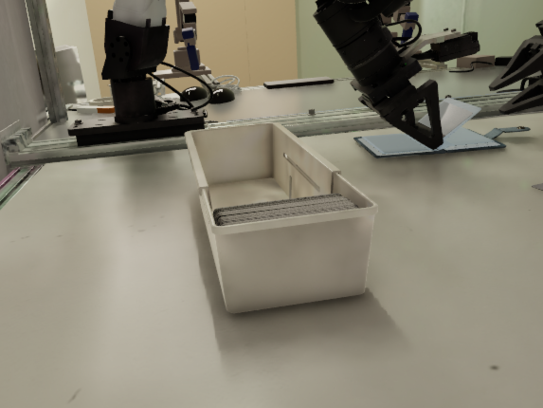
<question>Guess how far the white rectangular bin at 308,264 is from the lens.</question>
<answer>It's 29.8 centimetres away.</answer>
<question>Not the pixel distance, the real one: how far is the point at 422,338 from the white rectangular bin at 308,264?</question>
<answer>The distance is about 7.3 centimetres.</answer>
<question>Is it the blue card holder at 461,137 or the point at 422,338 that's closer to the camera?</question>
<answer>I'd say the point at 422,338.</answer>
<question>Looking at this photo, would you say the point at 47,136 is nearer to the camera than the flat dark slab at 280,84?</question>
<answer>Yes.</answer>
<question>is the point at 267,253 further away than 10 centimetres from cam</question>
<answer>Yes.</answer>
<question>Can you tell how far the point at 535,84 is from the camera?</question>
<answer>The point at 535,84 sits about 66.2 centimetres away.</answer>
